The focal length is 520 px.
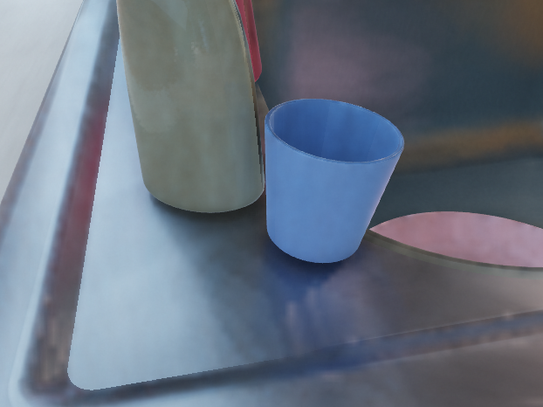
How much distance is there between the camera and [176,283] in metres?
0.147

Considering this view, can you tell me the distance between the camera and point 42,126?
0.217 m

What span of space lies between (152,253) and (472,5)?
1.428ft

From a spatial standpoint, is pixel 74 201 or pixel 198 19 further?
pixel 74 201

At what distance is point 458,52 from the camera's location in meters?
0.500

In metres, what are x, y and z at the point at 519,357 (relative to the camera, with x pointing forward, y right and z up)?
(0.119, 0.056, -0.035)

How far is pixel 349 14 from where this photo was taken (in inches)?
18.06

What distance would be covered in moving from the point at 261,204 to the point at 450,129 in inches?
16.56

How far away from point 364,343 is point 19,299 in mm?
91

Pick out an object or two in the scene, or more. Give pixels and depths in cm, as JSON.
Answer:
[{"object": "small blue cup", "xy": [312, 146], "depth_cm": 16.2}, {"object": "grey-green bottle", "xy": [196, 165], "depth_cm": 15.8}]

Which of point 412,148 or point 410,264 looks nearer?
point 410,264

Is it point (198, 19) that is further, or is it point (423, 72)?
point (423, 72)

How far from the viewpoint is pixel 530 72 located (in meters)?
0.527

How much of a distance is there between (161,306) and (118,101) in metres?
0.138

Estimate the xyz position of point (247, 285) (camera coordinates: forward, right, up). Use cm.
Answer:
(14.6, -0.7, -2.3)

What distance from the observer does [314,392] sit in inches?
4.44

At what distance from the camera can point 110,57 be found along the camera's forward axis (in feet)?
0.952

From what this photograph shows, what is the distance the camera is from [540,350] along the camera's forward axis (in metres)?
0.120
